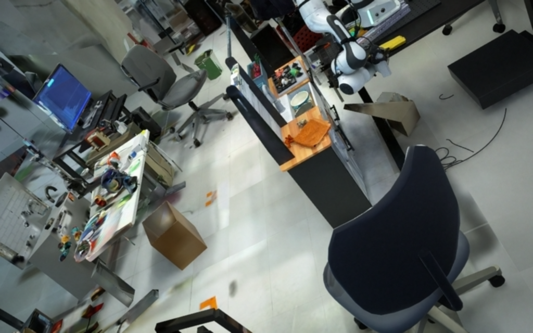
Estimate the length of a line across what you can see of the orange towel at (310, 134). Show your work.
Actual size: about 17.6 cm
Endpoints: (301, 145), (323, 120)
Apparent size = sqrt((323 - 301)^2 + (145 - 120)^2) = 33 px
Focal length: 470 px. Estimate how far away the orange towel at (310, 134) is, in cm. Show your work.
Depth = focal length * actual size / apparent size = 470 * 17.6 / 33 = 250.7 cm
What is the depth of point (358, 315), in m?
1.68
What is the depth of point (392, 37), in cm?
240.8
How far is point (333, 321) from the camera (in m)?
2.33
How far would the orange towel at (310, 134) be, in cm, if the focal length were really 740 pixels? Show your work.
Depth = focal length * actual size / apparent size = 740 * 17.6 / 33 = 394.7 cm
